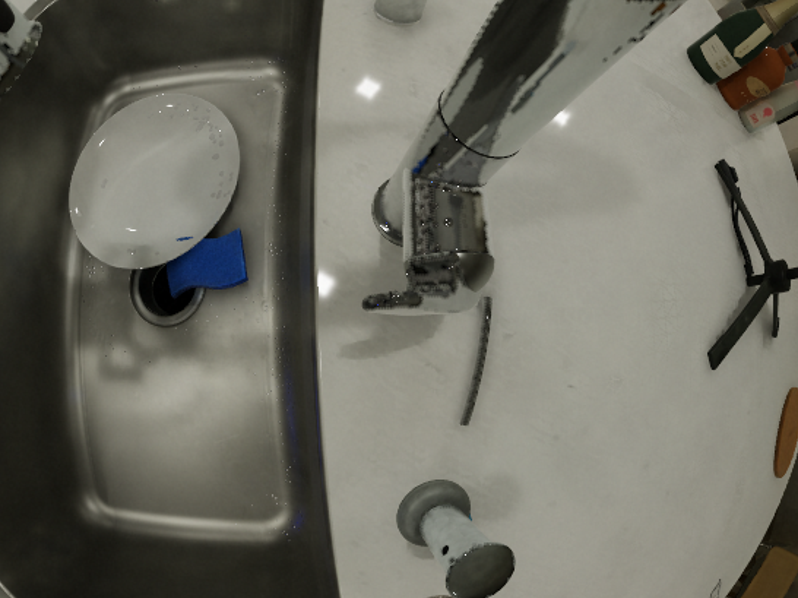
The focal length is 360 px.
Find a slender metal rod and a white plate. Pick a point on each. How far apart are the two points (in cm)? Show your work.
Slender metal rod: pixel (472, 389), depth ≈ 22.5 cm
White plate: pixel (165, 165), depth ≈ 42.7 cm
Difference in the image plane ≈ 44.5 cm
Depth difference = 42.7 − 22.5 = 20.2 cm
Total distance = √(difference in the image plane² + depth difference²) = √(44.5² + 20.2²) = 48.9 cm
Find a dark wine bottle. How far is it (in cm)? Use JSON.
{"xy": [711, 57], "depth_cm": 34.0}
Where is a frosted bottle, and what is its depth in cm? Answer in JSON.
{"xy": [753, 126], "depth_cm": 38.9}
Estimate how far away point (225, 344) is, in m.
0.428
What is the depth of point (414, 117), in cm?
24.6
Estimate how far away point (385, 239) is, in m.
0.231
